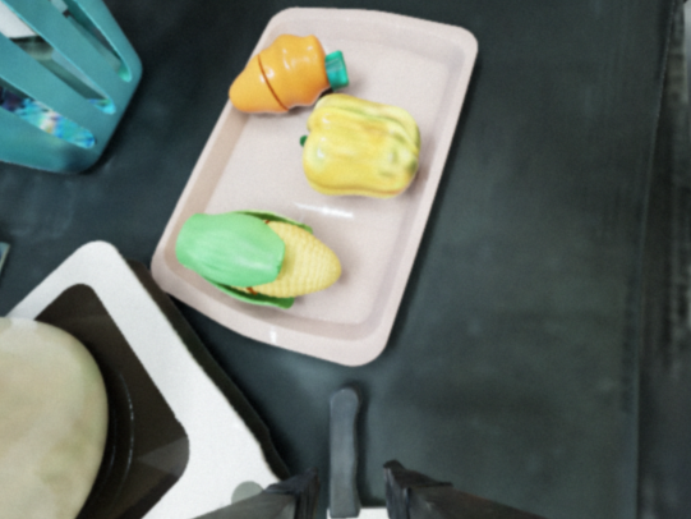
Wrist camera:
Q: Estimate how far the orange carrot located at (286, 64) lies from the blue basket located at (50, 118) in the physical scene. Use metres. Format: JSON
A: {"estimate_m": 0.220}
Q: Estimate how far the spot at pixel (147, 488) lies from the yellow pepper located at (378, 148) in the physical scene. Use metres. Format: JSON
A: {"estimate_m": 0.178}
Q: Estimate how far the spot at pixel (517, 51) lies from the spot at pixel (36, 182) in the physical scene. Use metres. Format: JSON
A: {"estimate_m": 0.365}
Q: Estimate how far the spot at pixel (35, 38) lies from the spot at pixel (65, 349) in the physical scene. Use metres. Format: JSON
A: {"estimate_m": 0.224}
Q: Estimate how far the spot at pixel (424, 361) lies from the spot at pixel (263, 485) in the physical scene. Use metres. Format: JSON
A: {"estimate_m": 0.089}
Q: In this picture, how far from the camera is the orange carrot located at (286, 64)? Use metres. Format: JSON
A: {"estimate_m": 0.147}
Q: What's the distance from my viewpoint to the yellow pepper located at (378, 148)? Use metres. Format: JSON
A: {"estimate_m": 0.119}
